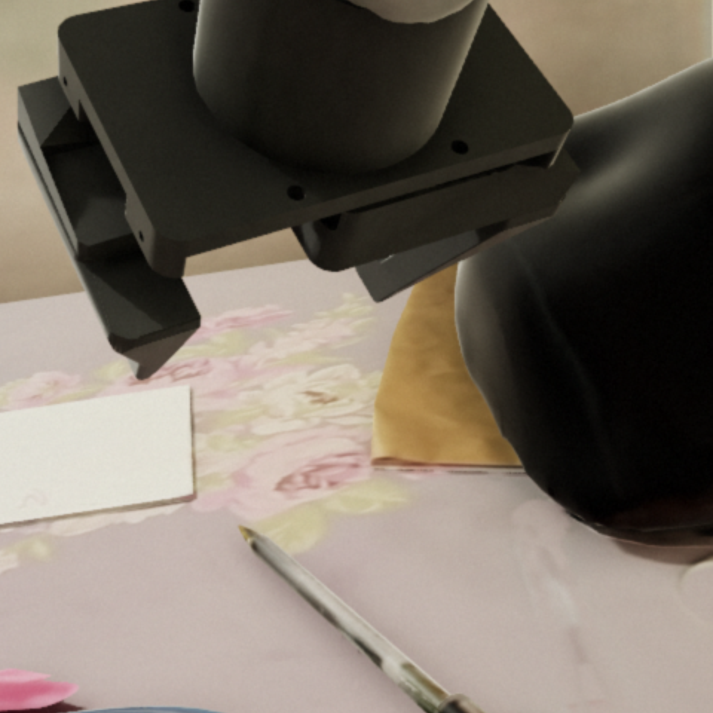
Prompt: Need depth of the crumpled pink scrap located at (3, 689) from the camera. No need to be exact.
Response: About 0.35 m from the camera.

Prompt: From this vantage point, how far off is the ballpoint pen located at (284, 562)? No need to be exact.
Response: The ballpoint pen located at (284, 562) sits about 0.40 m away.

Prompt: From this vantage point, how far off is the surface at (473, 306)? No need to be exact.
Response: Estimated at 0.49 m.

